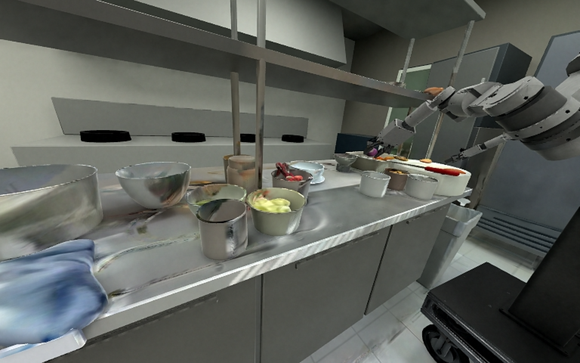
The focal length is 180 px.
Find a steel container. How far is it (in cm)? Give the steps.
Location: (215, 215)
Edges: (222, 199), (222, 259)
Apparent span = 259 - 199 = 60 px
Physical span ≈ 14.4 cm
Depth = focal length × physical span / apparent span = 180 × 14.4 / 60 = 43.2 cm
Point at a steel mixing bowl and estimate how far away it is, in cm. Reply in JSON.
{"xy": [146, 182], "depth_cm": 50.1}
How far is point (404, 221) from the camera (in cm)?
81.6
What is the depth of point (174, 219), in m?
0.52
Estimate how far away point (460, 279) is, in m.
0.92
